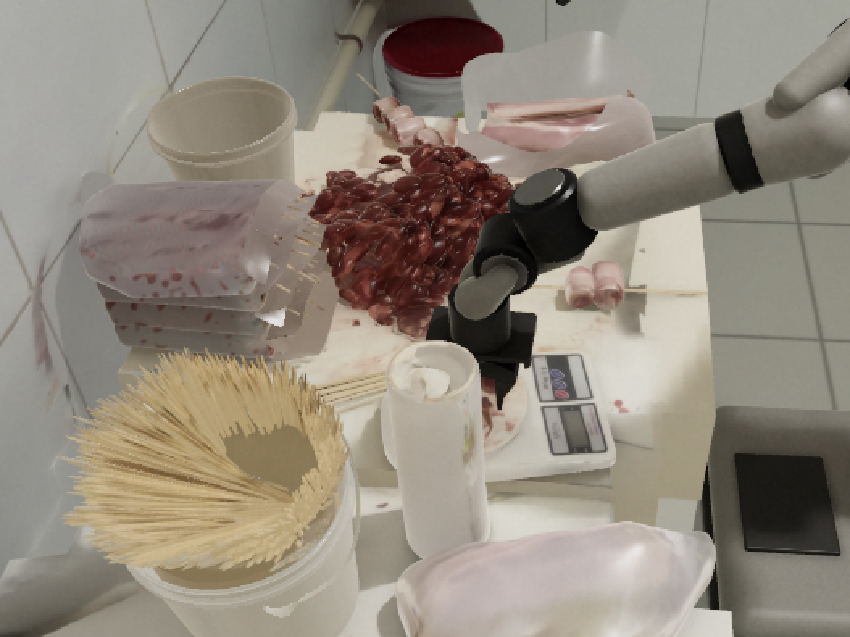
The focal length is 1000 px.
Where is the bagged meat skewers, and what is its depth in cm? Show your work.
Location: (249, 215)
Edges: (80, 233), (293, 242)
Apparent size = √((293 − 80)² + (242 − 233)²) = 213 px
Actual size ≈ 23.3 cm
Distance = focal length × actual size / apparent size = 1000 × 23.3 / 213 = 109.4 cm
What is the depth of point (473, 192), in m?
1.284
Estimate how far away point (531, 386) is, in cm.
107.4
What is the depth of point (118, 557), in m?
0.693
